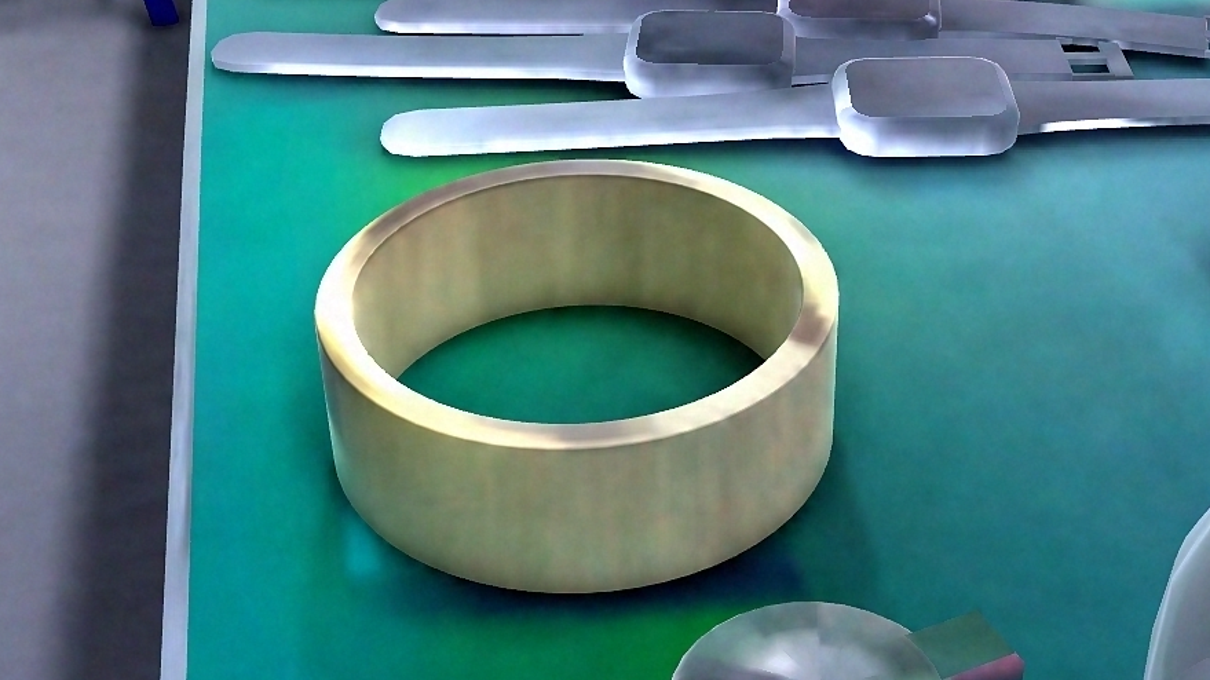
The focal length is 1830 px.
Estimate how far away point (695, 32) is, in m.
0.483
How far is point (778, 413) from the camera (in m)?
0.316
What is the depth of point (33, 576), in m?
1.411
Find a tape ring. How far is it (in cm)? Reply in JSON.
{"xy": [490, 244], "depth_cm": 37.9}
